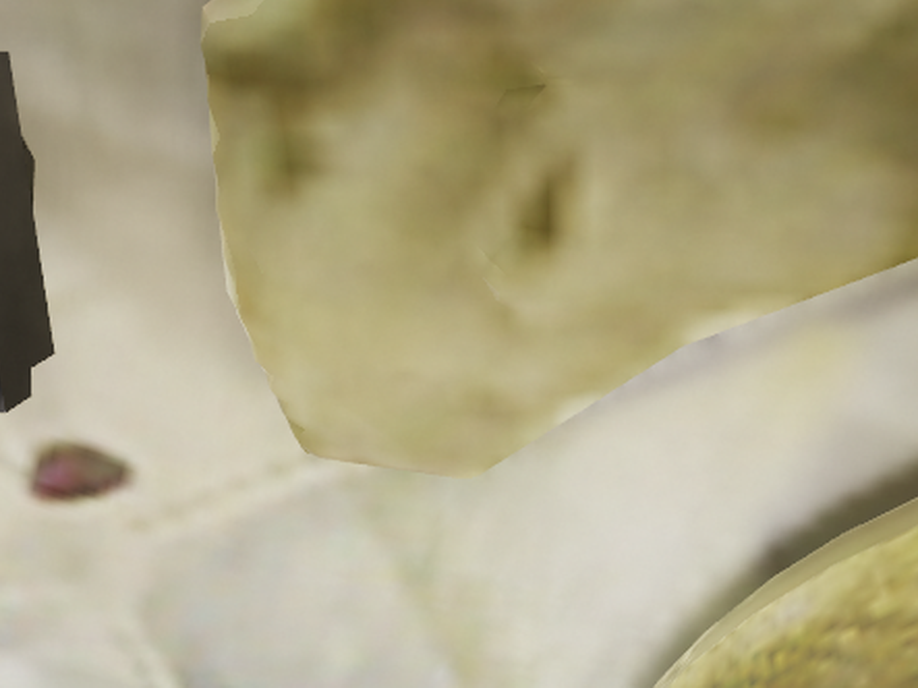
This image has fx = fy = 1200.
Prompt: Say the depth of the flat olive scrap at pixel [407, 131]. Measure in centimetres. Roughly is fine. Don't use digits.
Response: Nine centimetres.

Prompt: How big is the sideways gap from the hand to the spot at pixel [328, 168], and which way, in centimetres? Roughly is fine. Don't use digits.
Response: Two centimetres left.

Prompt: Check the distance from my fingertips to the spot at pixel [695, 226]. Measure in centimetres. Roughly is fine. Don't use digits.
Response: Two centimetres.

